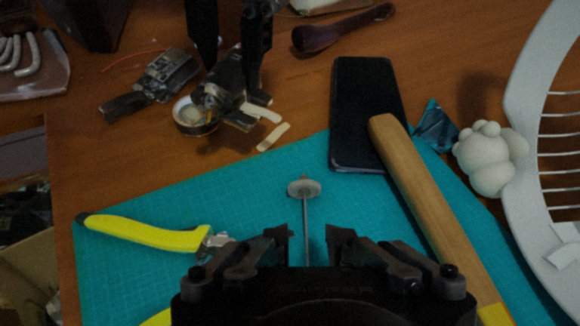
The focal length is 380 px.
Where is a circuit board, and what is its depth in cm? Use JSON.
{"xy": [159, 89], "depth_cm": 38.9}
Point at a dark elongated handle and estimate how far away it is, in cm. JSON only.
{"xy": [317, 35], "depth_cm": 41.0}
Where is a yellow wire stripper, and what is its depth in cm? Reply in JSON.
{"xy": [113, 223], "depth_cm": 28.6}
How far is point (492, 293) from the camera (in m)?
0.242
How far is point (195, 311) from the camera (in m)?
0.109
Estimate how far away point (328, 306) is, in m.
0.086
